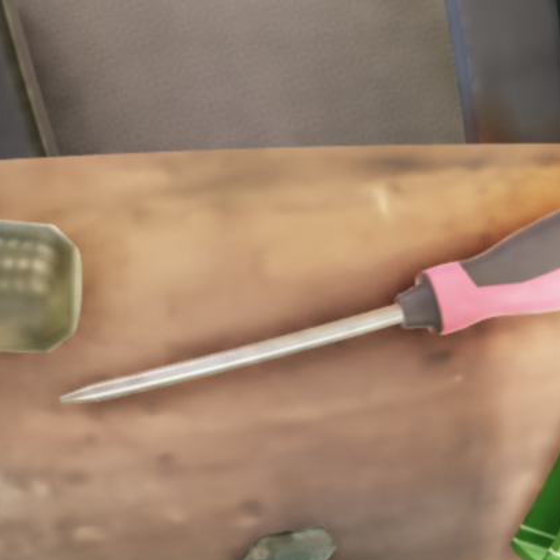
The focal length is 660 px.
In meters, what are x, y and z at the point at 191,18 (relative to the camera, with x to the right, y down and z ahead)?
(-0.127, -0.387, 0.913)

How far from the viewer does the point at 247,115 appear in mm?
940

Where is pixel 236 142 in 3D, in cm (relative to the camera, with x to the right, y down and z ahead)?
(-6.2, -20.0, 94.1)

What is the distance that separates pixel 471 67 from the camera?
1.374 ft

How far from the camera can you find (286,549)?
0.20 metres

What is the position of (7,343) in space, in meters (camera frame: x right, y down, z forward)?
(-0.064, 0.016, 0.147)

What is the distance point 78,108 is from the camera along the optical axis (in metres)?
0.90

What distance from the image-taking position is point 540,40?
0.43 meters

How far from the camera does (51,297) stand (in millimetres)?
144

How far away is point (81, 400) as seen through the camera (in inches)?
7.23

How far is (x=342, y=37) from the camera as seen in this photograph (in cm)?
95.3

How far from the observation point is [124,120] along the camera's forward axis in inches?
35.85
